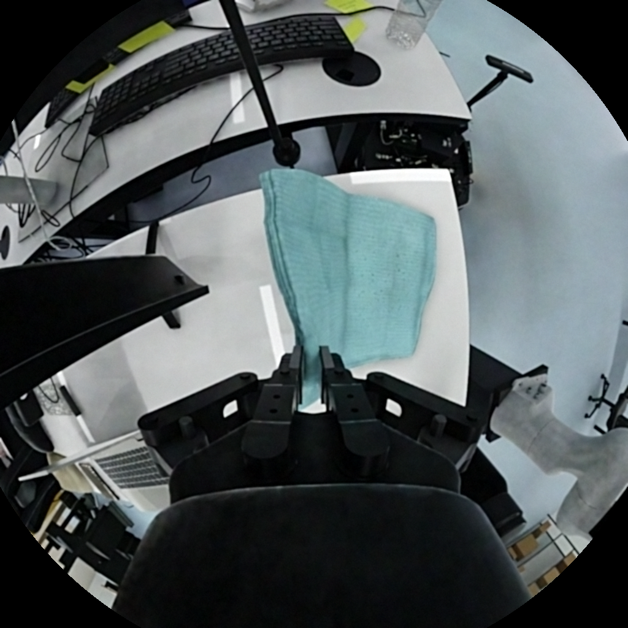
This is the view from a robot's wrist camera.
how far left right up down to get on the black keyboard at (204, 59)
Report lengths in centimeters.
15.4 left, 38.3 up
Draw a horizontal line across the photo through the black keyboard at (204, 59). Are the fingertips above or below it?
below
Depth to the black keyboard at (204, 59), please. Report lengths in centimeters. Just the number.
19.5
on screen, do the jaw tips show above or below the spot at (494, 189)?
below
